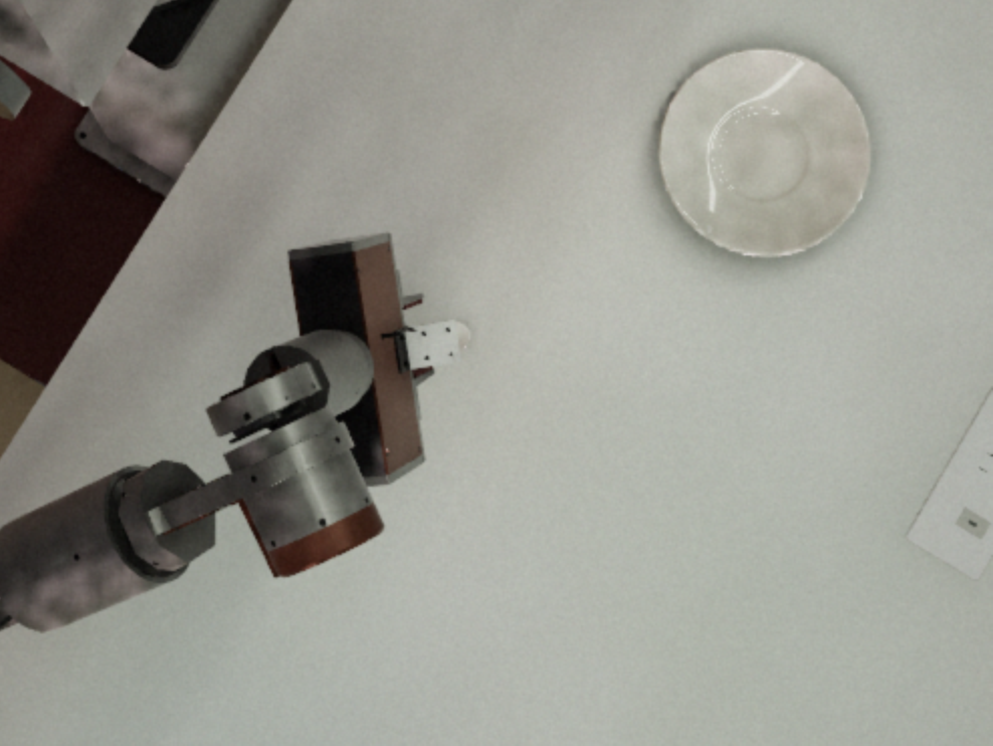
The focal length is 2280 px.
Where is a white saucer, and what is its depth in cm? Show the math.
Location: (784, 159)
Edges: (659, 152), (870, 152)
Apparent span = 870 - 659 = 211 px
Physical span ≈ 14.9 cm
Depth = focal length × physical span / apparent span = 2280 × 14.9 / 211 = 161.0 cm
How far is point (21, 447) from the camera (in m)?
1.611
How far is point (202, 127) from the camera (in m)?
1.699
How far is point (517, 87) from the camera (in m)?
1.640
